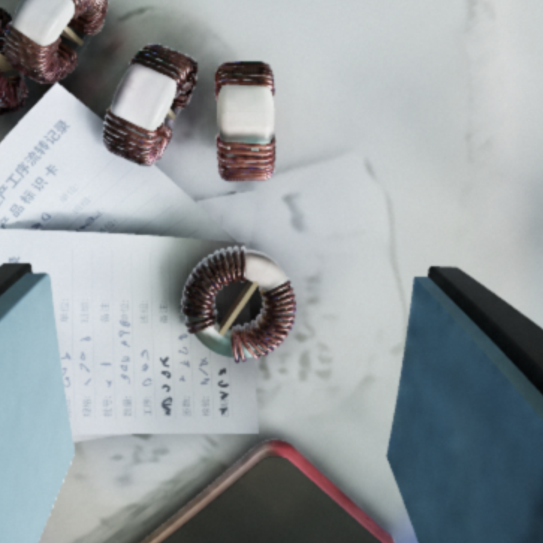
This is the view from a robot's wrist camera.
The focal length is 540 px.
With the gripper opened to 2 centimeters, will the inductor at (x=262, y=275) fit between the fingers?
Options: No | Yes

No

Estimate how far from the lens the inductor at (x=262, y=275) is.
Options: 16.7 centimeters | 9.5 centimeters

16.7 centimeters

